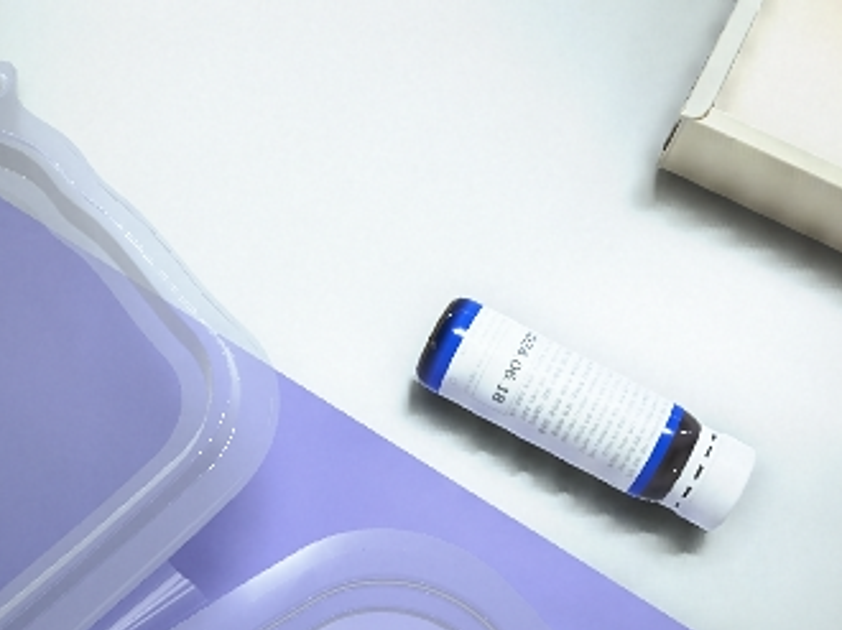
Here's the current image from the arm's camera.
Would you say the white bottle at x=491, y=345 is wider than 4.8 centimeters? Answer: No.
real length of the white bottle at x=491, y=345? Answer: About 6.5 centimeters.
